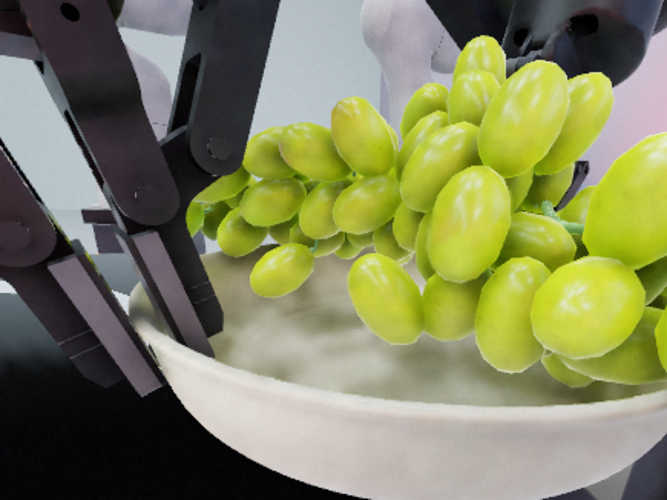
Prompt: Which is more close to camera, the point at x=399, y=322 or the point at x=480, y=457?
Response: The point at x=480, y=457.

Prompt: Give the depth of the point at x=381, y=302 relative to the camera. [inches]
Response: Roughly 4.0 inches.

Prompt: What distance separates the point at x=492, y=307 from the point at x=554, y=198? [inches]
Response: Roughly 2.3 inches.

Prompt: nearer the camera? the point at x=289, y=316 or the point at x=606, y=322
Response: The point at x=606, y=322.

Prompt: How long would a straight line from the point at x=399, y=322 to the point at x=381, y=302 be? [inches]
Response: Roughly 0.3 inches.

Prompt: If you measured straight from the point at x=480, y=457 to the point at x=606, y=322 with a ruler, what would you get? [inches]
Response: Roughly 1.3 inches.

